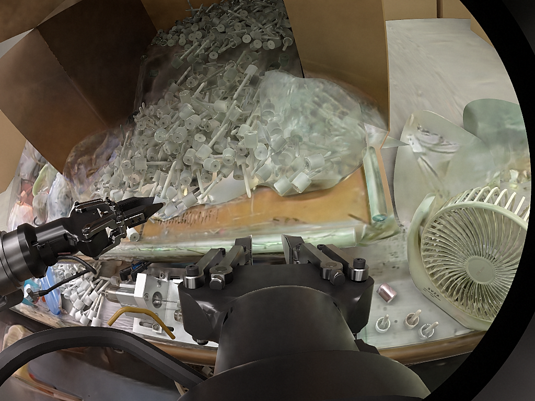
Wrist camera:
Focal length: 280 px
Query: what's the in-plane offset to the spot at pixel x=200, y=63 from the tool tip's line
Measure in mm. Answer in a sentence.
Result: For the TCP to aim directly at the spot at pixel x=200, y=63, the required in-plane correction is 122 mm to the left and 269 mm up.
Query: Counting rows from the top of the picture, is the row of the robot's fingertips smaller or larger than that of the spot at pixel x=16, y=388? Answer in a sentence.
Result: The row number is smaller for the robot's fingertips.
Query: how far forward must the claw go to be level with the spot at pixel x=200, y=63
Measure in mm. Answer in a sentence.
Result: The gripper's remaining advance to be level with the spot at pixel x=200, y=63 is 336 mm.
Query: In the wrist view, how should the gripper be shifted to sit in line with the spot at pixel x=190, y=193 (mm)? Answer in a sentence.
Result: The gripper is lined up with the spot at pixel x=190, y=193 once it moves 113 mm to the left and 10 mm up.
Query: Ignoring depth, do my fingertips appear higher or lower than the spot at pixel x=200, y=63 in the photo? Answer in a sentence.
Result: In the photo, the fingertips appear lower than the spot at pixel x=200, y=63.
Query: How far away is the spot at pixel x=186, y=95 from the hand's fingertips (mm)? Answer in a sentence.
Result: The separation between the fingertips and the spot at pixel x=186, y=95 measures 345 mm.
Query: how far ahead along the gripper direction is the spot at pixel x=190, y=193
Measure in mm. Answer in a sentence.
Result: The fingertips would draw level with the spot at pixel x=190, y=193 after a forward move of 211 mm.
